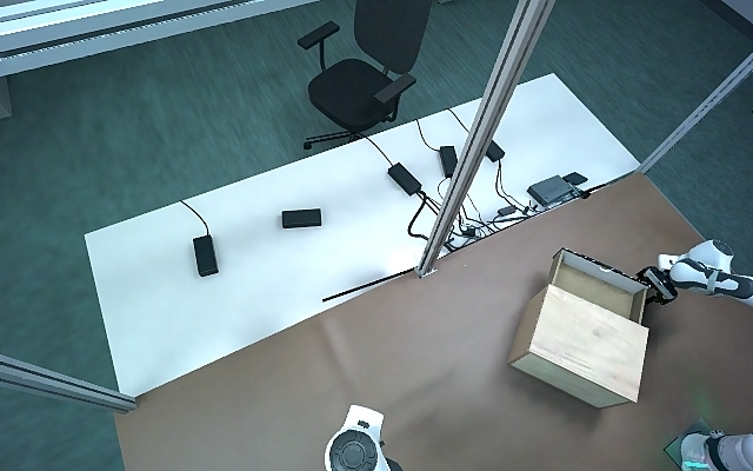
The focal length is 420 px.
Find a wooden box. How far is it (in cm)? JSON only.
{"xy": [597, 317], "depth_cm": 140.0}
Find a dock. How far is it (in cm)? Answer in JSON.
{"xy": [550, 192], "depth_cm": 187.6}
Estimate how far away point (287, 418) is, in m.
1.379
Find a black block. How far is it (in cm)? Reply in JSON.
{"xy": [294, 223], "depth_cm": 171.9}
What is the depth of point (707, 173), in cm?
300.0
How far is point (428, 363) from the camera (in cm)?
149.5
